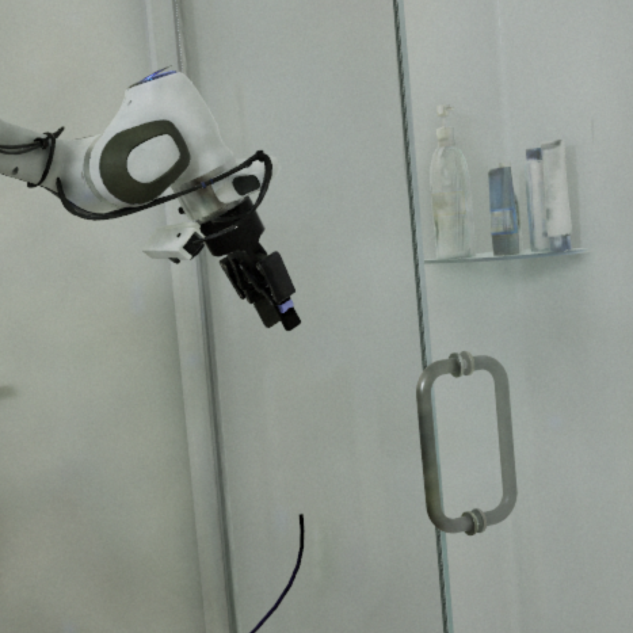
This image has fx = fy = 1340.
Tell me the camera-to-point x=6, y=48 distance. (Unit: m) 2.26m
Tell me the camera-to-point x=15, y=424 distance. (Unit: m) 2.29m
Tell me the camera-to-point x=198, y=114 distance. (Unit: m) 1.61m
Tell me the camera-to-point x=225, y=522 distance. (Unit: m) 2.45m
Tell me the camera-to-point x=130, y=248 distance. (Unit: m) 2.37m
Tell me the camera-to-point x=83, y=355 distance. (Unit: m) 2.34m
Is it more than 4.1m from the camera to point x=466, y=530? No
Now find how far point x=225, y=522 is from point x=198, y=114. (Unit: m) 1.04m
